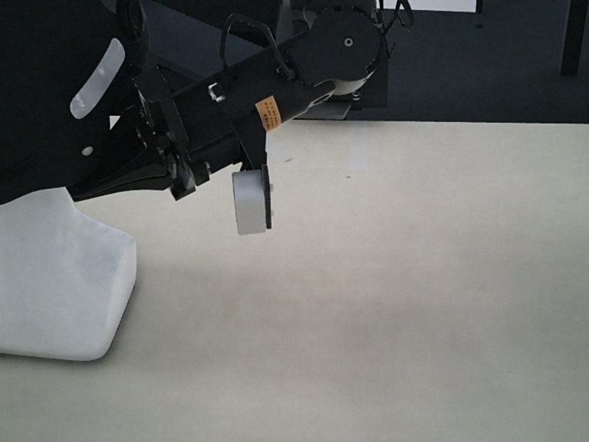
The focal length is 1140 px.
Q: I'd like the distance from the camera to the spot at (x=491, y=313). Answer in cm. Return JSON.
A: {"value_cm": 100.2}
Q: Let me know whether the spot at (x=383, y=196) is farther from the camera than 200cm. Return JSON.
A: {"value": false}
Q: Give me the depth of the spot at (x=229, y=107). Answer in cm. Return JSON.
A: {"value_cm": 83.3}
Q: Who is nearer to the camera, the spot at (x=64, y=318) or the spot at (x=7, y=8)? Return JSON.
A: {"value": "spot at (x=7, y=8)"}
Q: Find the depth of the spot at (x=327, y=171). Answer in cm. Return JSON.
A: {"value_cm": 117.1}
